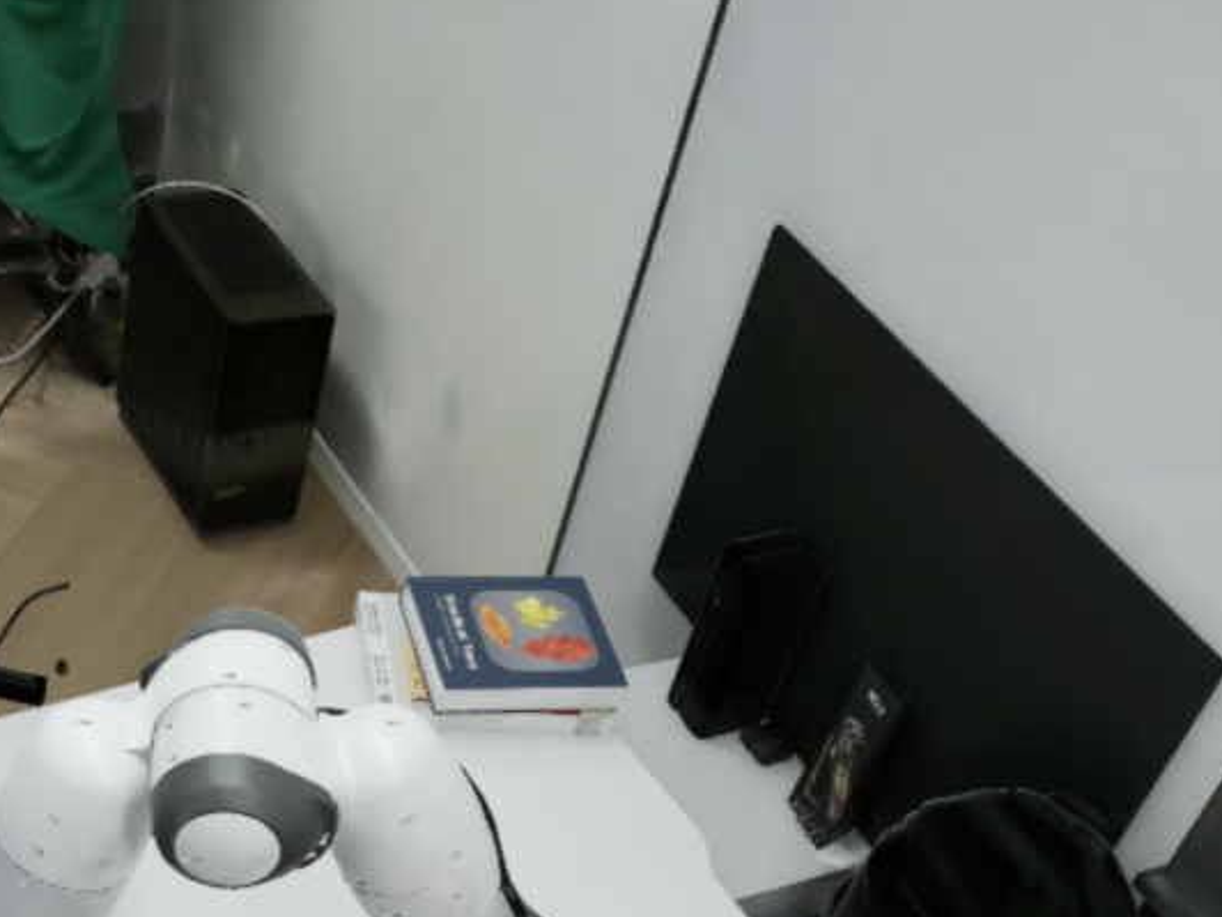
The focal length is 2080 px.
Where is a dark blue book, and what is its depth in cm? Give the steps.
Position in the image: (563, 651)
Endpoints: (413, 646), (610, 642)
Apparent size = sqrt((610 - 413)^2 + (646 - 642)^2) = 197 px
Physical size ≈ 24.4 cm
Depth = focal length * physical size / apparent size = 2080 * 24.4 / 197 = 257.6 cm
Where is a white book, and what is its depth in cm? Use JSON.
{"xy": [384, 614], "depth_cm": 258.6}
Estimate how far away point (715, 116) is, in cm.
276.8
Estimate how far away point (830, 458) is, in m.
2.69
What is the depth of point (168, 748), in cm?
136.7
